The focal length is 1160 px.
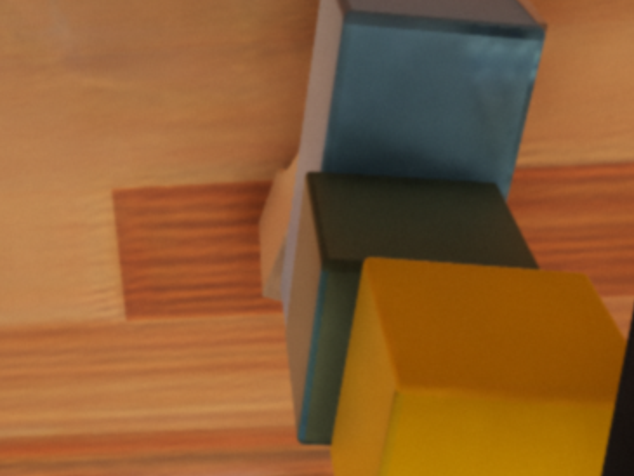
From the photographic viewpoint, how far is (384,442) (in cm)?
12.5

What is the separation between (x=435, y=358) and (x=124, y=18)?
0.12 metres

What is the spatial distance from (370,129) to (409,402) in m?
0.06

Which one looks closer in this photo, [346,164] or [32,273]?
[346,164]

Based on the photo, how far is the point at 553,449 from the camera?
0.414ft

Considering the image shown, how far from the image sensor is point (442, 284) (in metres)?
0.14

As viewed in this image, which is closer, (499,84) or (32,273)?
(499,84)

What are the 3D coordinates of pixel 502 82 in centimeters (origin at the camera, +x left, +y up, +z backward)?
(-2.6, 2.2, -16.7)

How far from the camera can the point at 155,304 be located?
0.811 feet

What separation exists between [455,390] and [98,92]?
0.411ft

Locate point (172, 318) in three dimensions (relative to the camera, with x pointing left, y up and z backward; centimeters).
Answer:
(3.1, -1.7, -24.9)

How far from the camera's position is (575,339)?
0.13 m

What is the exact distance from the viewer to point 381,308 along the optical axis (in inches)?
5.28

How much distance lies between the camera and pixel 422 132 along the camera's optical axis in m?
0.17

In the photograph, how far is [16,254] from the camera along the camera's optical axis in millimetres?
240

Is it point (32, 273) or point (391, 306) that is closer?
point (391, 306)

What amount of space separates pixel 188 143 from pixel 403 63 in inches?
3.02
